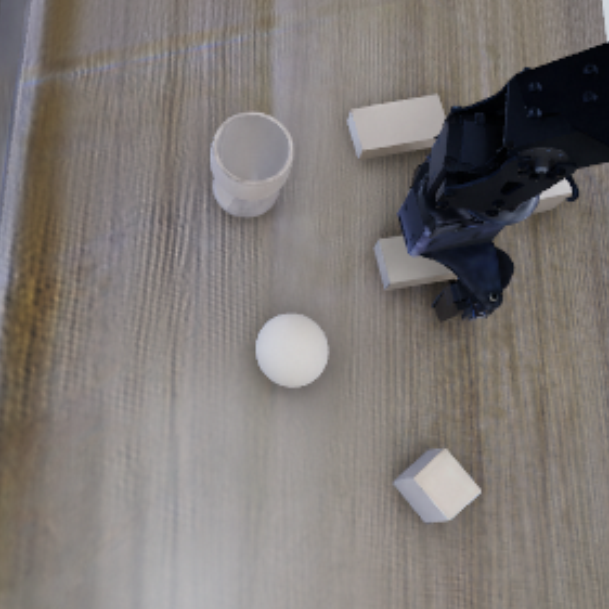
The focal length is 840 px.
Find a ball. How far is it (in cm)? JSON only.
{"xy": [287, 360], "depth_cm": 47.2}
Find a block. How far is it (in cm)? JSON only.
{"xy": [445, 477], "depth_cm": 45.5}
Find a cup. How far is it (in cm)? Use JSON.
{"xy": [239, 185], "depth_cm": 48.7}
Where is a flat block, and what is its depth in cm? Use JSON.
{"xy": [406, 126], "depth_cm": 54.6}
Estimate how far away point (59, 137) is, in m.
0.552
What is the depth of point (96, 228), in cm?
53.4
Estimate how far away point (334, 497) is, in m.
0.487
